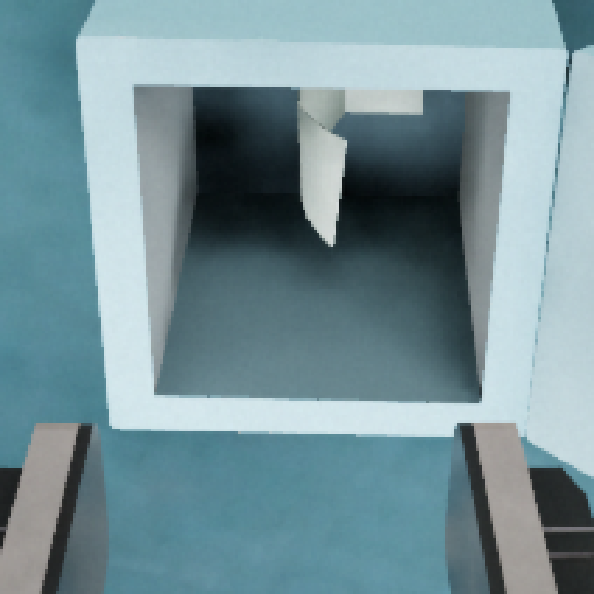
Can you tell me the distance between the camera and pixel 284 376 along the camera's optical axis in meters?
0.242

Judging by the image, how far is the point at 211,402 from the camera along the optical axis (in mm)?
237

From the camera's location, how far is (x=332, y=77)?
0.206 meters

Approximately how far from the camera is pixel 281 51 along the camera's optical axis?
0.205 m

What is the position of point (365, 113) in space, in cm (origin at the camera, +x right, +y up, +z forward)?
(1.4, 3.7, 28.9)

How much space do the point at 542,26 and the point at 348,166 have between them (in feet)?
0.294

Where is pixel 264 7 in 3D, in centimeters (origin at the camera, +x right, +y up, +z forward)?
(-0.5, 4.3, 21.5)

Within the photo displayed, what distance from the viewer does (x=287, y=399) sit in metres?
0.249

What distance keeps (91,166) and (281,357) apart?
0.052 metres

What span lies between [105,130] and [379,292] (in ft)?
0.239

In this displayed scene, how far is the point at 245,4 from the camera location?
216 mm

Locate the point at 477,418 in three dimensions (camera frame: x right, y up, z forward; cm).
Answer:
(3.0, -2.0, 23.7)

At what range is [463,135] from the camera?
28.9 cm

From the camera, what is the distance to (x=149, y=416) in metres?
0.239

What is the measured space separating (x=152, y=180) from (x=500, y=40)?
61 mm

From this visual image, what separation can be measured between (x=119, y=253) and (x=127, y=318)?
0.039 ft

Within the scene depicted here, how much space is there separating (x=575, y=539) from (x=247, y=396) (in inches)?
3.73

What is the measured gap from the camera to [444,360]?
0.246 meters
